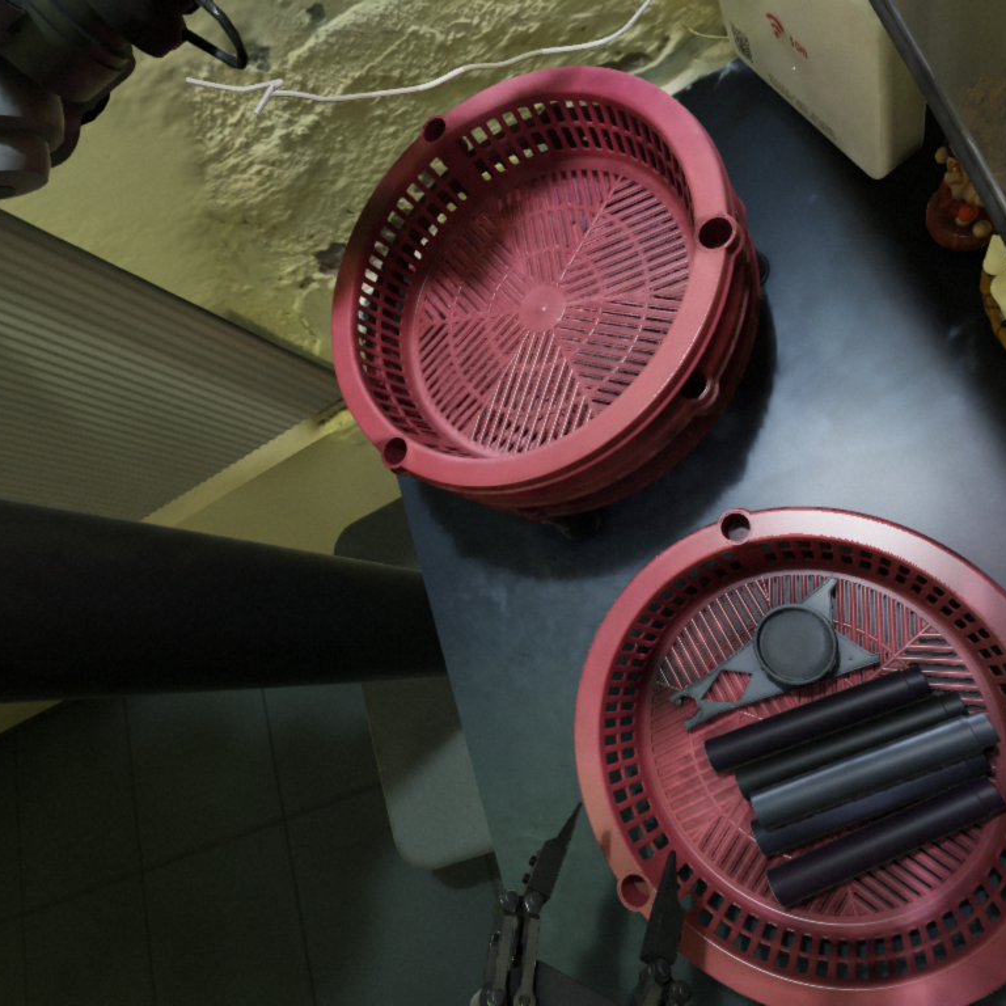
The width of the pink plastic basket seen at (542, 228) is 312 millimeters.
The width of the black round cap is 55 millimeters.
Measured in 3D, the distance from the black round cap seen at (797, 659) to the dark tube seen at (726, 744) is 79 millimeters.
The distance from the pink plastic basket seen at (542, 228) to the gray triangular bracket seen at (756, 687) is 386 millimeters.
